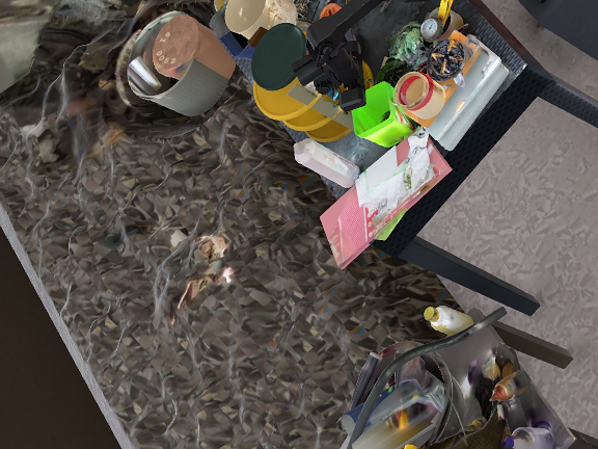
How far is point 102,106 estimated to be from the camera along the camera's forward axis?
6100 millimetres

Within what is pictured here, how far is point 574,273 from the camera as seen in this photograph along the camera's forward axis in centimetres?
500.7

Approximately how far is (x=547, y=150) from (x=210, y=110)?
1.337 metres

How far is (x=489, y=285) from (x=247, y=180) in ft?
3.451

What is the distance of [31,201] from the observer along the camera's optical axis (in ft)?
20.863

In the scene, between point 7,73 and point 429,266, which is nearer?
point 429,266

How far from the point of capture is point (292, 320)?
17.665 feet

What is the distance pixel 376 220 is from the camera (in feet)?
14.934

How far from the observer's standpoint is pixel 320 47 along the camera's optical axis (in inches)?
167.47

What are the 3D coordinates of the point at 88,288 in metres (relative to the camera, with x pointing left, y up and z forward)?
(0.693, -0.211, 6.004)

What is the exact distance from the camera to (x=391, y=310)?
5.206 metres

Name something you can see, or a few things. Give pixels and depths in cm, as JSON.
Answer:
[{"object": "orange flat box", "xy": [472, 48], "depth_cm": 438.6}, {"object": "crumpled white packet", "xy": [385, 184], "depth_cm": 456.5}, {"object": "pale grey case", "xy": [464, 123], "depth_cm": 443.8}, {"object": "pink flat packet", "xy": [345, 217], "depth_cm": 463.1}]

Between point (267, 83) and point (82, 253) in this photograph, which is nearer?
point (267, 83)

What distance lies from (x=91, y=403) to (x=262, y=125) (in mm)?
1160

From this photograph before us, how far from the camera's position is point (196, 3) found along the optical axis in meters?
6.132

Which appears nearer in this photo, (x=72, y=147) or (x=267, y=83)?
(x=267, y=83)

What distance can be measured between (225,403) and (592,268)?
120.2 centimetres

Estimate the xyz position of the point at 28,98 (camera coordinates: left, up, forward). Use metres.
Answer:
(0.966, 0.450, 6.495)
